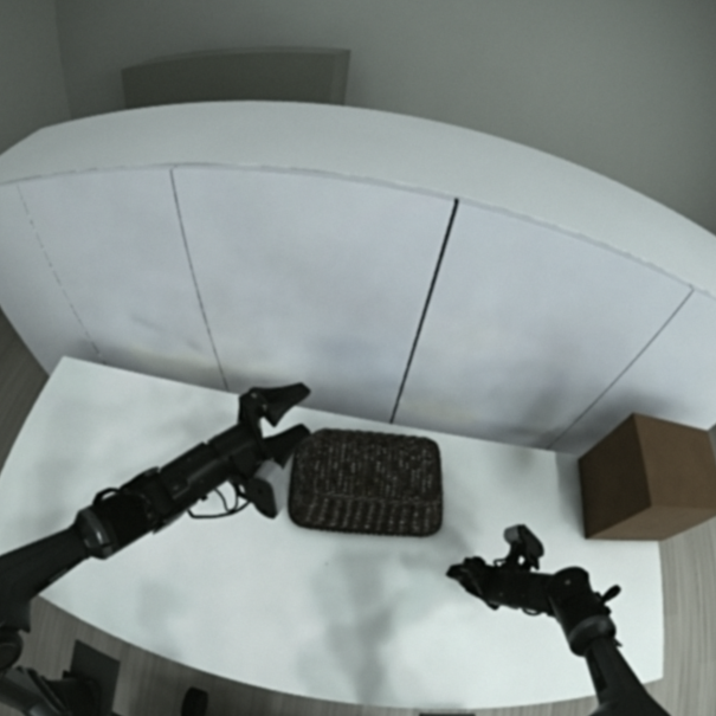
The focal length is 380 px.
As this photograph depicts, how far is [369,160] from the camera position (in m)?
0.53

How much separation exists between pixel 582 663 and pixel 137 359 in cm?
126.7

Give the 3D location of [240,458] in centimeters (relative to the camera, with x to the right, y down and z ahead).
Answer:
(-13.5, 11.3, 41.2)

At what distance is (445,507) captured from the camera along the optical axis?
0.69 meters

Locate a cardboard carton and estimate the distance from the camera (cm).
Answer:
(646, 466), 53.0 cm

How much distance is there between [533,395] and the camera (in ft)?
2.45

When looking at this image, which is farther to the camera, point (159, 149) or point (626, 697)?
point (159, 149)

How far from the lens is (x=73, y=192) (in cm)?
52.9

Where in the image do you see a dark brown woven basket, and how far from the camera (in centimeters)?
(405,522), 62.5 centimeters

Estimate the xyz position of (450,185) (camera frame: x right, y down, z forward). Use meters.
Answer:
(0.128, -0.250, 0.500)

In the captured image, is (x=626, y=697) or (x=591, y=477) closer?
(x=626, y=697)

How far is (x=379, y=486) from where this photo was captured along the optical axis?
1.982 ft

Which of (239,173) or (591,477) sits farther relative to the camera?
(591,477)

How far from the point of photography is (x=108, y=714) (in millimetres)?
333

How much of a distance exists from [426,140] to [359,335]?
39.5cm

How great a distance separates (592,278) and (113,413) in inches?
38.92

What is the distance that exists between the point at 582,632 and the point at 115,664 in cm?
69.5

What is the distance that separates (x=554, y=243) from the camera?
479 millimetres

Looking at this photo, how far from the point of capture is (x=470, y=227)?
0.50 m
